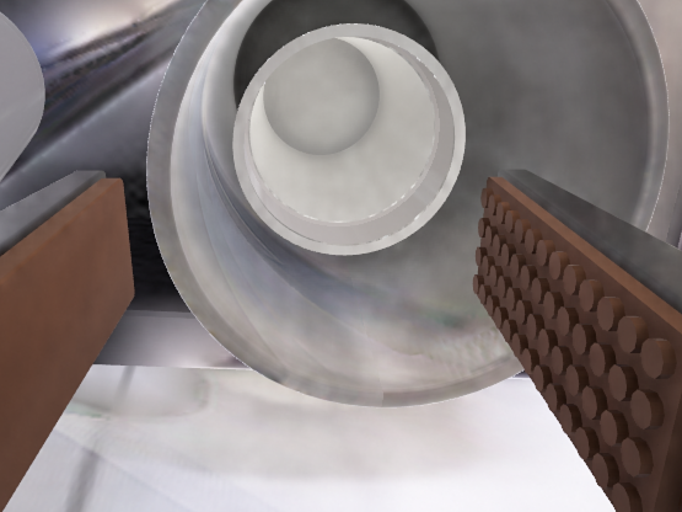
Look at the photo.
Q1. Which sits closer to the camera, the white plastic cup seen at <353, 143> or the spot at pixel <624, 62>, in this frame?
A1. spot at pixel <624, 62>

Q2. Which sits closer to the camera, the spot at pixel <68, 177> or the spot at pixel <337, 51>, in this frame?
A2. spot at pixel <68, 177>

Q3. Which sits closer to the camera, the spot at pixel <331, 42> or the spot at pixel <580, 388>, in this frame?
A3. spot at pixel <580, 388>

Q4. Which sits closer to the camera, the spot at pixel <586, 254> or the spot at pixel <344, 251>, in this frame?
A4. spot at pixel <586, 254>

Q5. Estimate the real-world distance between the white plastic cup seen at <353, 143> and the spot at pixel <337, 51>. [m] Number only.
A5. 0.041

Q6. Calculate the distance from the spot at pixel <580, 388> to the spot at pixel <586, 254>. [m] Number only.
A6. 0.014

